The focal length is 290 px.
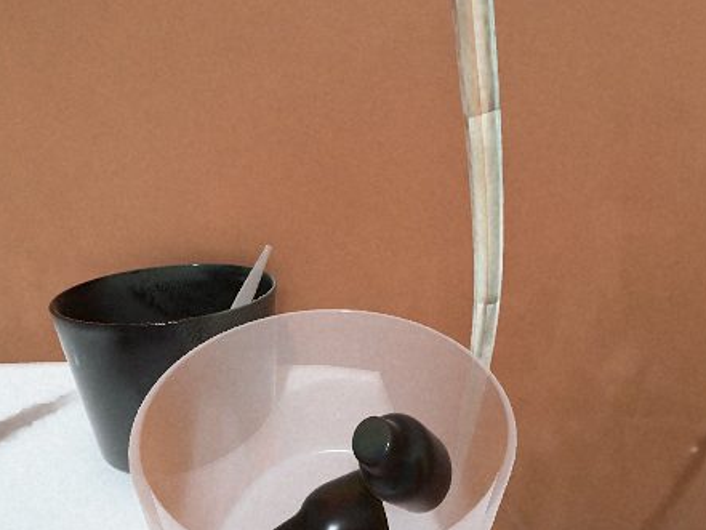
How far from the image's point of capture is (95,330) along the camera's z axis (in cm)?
7.8

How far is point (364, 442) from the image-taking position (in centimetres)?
6.1

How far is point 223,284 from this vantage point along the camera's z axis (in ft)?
0.466

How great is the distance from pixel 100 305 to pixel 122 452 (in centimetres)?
5.3

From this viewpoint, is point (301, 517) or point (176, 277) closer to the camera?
point (301, 517)

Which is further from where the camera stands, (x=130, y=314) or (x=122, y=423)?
(x=130, y=314)

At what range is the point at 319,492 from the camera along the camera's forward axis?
6.9 centimetres

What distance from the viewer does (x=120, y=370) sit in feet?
0.267

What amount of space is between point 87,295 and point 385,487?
0.384ft

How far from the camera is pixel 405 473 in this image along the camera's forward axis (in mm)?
59

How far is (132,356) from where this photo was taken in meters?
0.080

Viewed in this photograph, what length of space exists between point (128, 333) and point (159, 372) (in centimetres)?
1.3

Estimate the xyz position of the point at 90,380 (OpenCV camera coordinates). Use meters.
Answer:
(-0.073, 0.032, 0.084)

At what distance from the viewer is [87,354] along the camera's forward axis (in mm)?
81

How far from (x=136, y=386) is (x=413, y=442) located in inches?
3.01

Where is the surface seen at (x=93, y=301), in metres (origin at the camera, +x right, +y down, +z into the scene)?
(-0.093, 0.014, 0.111)
